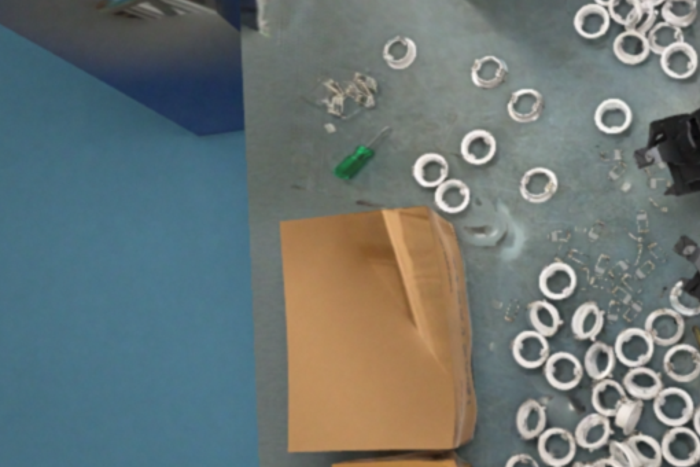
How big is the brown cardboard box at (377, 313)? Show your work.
Actual span ≈ 37.5 cm
Edges: (374, 210), (383, 449)
Span in pixels = √((383 - 374)² + (449 - 210)²) = 239 px
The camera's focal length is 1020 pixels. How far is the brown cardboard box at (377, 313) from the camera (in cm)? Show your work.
Depth = focal length · actual span / span in pixels = 1020 · 37.5 / 239 = 160.0 cm
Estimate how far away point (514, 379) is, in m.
1.739
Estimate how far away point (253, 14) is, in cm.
197.1
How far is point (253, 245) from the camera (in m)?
1.888
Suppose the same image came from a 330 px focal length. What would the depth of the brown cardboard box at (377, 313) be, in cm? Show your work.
Depth = focal length · actual span / span in pixels = 330 · 37.5 / 239 = 51.8 cm
